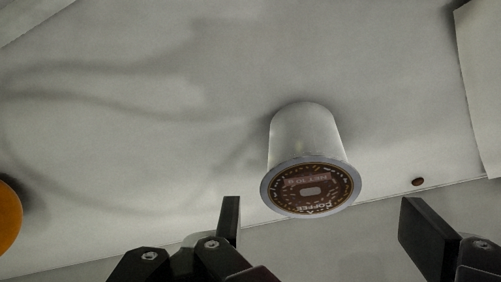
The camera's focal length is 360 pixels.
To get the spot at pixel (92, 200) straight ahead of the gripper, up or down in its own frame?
down

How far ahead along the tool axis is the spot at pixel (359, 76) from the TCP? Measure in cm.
3.7cm

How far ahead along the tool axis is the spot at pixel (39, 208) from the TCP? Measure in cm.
9.6cm

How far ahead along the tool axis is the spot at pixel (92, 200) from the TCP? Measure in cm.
9.1cm

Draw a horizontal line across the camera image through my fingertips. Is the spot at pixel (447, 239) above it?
no

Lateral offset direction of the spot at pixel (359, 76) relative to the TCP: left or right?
right

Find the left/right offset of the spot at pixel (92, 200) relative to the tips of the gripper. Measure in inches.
5.9in to the left

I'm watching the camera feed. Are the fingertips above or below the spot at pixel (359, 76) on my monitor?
below

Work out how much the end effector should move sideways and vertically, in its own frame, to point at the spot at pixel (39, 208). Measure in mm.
193mm to the left, then 47mm down

